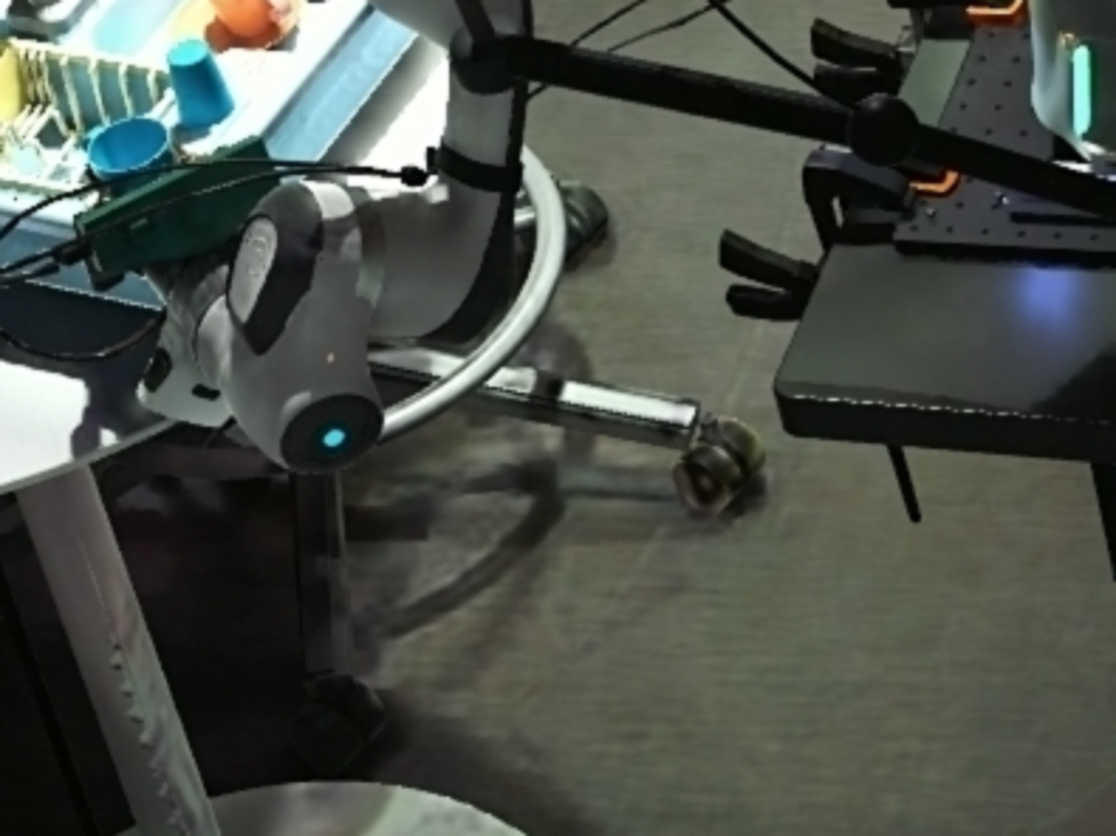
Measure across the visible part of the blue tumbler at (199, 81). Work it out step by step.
Actual span: about 6.2 cm
Opposite edges: (189, 39), (210, 126)
Apparent span = sqrt((210 - 189)^2 + (126 - 39)^2) = 89 px
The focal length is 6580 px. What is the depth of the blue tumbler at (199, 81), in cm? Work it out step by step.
Depth = focal length * actual span / apparent span = 6580 * 6.2 / 89 = 458.4 cm
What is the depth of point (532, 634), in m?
5.78
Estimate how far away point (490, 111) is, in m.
4.22
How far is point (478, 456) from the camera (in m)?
5.98
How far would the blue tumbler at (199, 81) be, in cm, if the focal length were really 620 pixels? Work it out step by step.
Depth = focal length * actual span / apparent span = 620 * 6.2 / 89 = 43.2 cm
